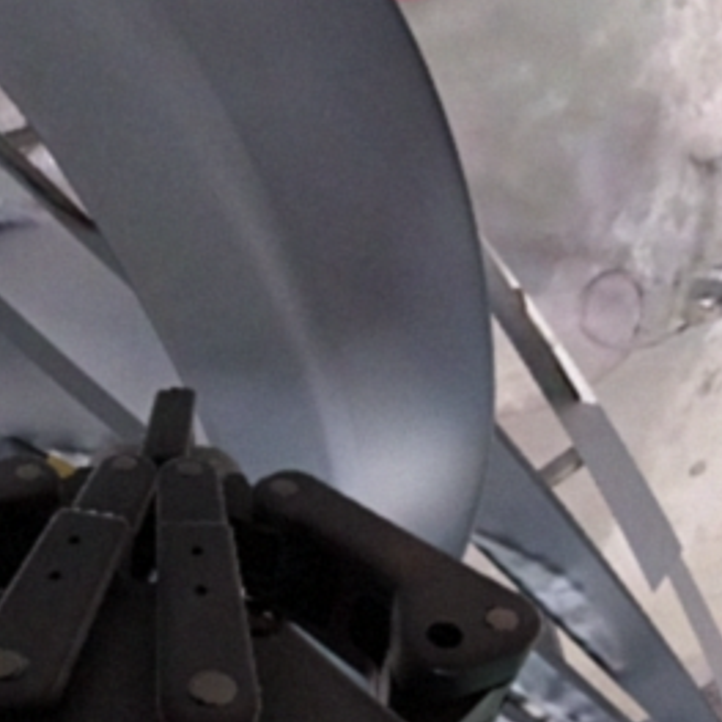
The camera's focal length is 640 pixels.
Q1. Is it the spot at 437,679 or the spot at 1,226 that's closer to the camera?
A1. The spot at 437,679.

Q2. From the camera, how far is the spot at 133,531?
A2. 0.102 m.

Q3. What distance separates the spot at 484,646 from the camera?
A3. 0.086 m.

